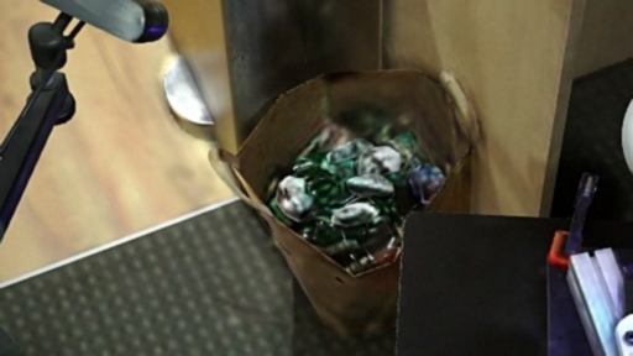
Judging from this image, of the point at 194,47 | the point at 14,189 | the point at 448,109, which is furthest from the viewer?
the point at 194,47

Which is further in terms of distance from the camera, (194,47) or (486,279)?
(194,47)

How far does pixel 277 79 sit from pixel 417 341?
0.853 meters

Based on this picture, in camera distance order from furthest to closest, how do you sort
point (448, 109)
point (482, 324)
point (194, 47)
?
point (194, 47) → point (448, 109) → point (482, 324)

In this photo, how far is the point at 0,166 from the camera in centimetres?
125.5

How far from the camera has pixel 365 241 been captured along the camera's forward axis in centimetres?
240.6

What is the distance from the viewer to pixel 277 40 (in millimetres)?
2391

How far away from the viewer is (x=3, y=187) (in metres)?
1.243

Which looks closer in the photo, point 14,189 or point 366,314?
point 14,189

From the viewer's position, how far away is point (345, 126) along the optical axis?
248.3 cm

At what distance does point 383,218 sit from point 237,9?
37.4cm

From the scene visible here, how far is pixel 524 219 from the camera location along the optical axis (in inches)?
69.82

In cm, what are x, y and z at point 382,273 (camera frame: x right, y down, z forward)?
(9.7, 14.0, 239.8)

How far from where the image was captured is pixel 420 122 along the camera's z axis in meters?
2.493

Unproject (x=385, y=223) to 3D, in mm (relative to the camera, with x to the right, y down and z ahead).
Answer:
(101, 66, 2401)

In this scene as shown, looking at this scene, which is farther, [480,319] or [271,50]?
[271,50]

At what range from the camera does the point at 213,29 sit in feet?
8.038

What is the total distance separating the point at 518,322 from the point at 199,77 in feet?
3.779

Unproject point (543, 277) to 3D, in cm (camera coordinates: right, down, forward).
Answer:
(24.0, 10.5, 173.0)

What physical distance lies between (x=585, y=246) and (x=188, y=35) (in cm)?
111.4

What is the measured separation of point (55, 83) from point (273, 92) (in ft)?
3.927

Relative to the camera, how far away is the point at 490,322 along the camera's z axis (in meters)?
1.701

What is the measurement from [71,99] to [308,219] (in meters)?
1.123
